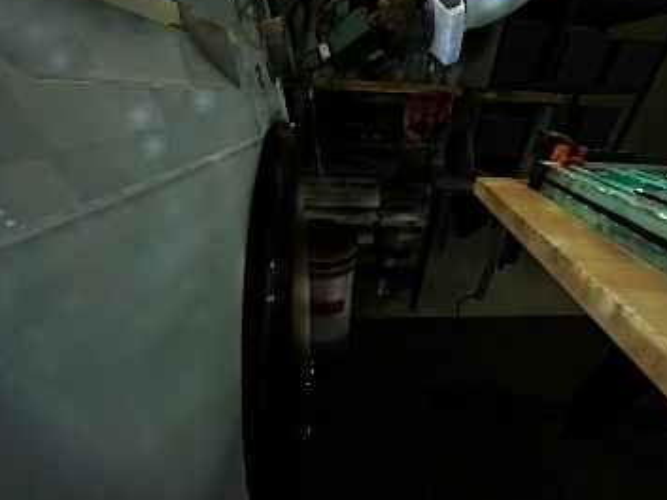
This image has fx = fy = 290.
**How far does the camera sit from pixel <331, 170>?**
1.094 m

**At what distance from the camera does pixel <310, 65> appear?**
0.457 m

**Looking at this photo, is pixel <626, 489> farther from the camera than pixel <550, 131>?**
Yes

